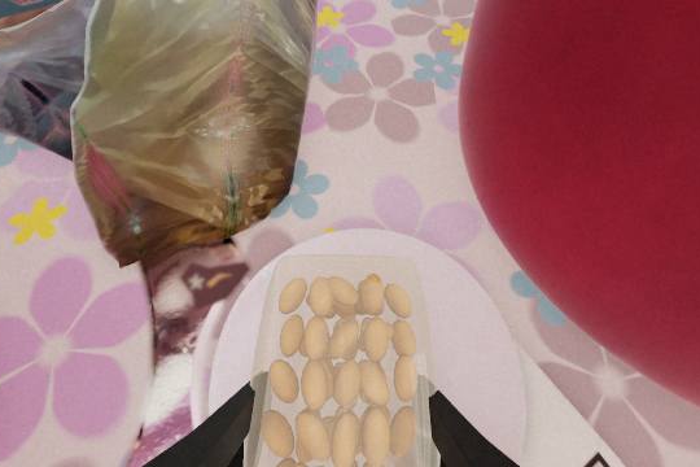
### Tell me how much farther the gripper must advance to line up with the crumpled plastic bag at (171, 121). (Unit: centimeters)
7.5 centimeters

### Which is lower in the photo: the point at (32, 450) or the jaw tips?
the point at (32, 450)

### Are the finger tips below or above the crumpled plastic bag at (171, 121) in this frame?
below

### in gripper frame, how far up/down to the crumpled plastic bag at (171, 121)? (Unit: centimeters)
9.0 centimeters up

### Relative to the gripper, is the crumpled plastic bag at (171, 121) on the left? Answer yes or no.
yes

